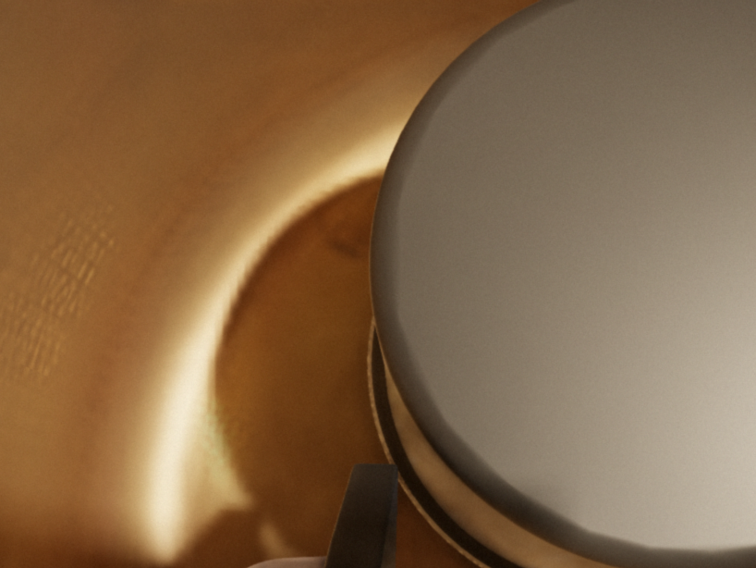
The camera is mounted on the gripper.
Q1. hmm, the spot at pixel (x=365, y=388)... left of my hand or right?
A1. Left.

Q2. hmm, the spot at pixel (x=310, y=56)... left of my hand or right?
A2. Left.

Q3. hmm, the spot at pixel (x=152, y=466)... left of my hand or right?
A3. Left.

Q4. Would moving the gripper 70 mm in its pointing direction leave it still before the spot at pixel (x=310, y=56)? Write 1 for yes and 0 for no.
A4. 0

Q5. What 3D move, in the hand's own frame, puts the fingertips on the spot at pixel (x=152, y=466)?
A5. Left 100 mm, down 14 mm, forward 41 mm.

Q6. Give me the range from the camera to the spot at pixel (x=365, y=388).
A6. 222 mm.

